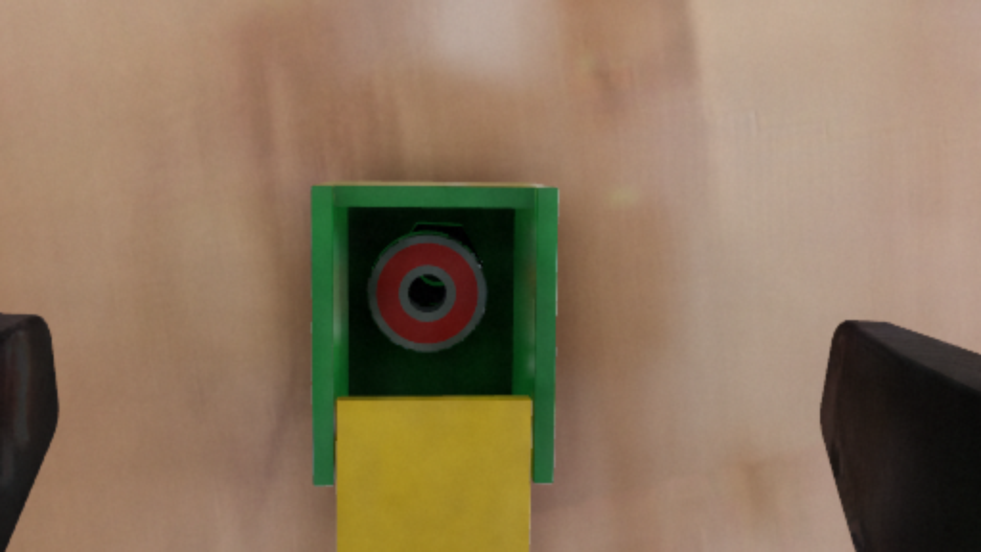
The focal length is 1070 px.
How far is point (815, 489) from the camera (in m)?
0.194
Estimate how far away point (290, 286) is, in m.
0.183
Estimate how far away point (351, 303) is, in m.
0.181
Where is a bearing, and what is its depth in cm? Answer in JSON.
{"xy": [462, 303], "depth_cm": 16.9}
